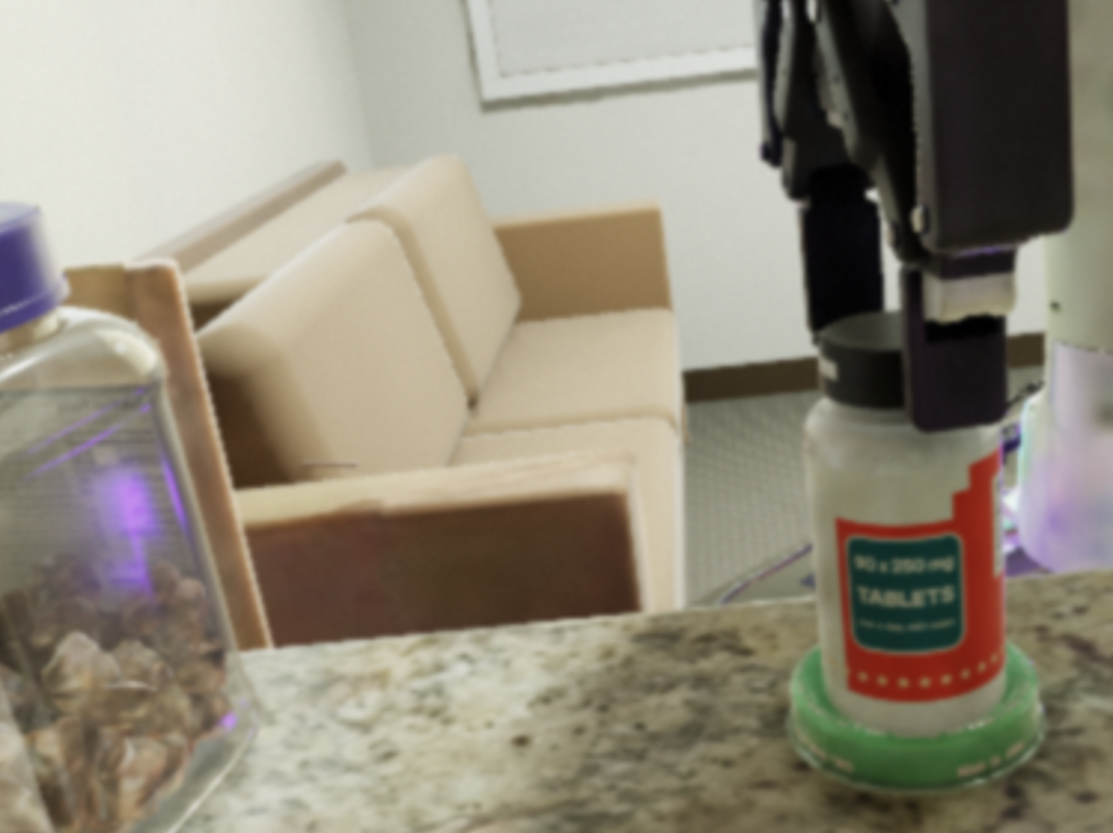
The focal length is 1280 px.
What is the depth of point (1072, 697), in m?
0.377
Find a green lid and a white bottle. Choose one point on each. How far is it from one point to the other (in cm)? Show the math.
Green lid: at (1004, 754), depth ≈ 34.5 cm
White bottle: at (915, 670), depth ≈ 33.2 cm
Difference in the image plane ≈ 3.6 cm
Depth difference = 34.5 − 33.2 = 1.3 cm
Total distance = √(difference in the image plane² + depth difference²) = √(3.6² + 1.3²) = 3.8 cm
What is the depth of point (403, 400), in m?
1.863
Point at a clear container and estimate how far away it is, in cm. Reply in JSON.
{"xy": [37, 617], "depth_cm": 30.7}
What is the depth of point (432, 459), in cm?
191.0
